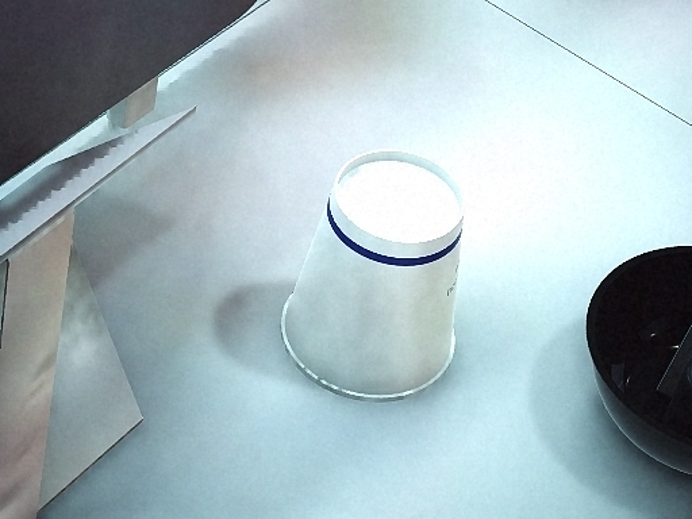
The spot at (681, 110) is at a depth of 46.3 inches.
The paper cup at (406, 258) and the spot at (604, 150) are 8.5 inches apart.
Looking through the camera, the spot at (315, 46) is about 45.9 inches away.
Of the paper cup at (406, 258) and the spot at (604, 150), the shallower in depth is the paper cup at (406, 258).
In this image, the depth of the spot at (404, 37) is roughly 46.5 inches.
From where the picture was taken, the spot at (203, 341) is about 40.2 inches away.
